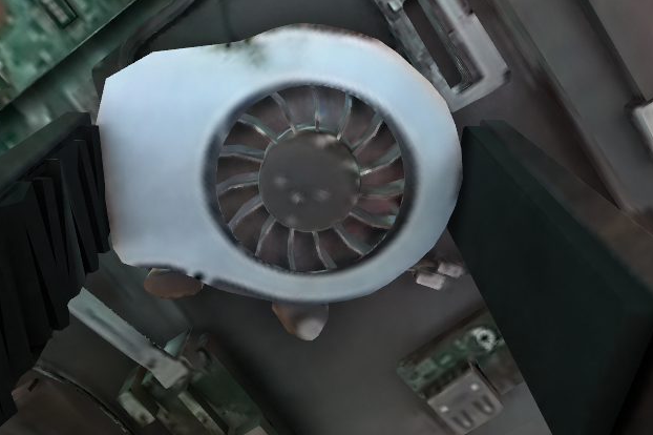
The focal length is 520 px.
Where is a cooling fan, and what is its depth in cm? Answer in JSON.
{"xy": [190, 160], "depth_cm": 8.3}
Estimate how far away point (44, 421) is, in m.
0.131
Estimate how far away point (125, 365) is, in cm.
12.6
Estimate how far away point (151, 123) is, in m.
0.081
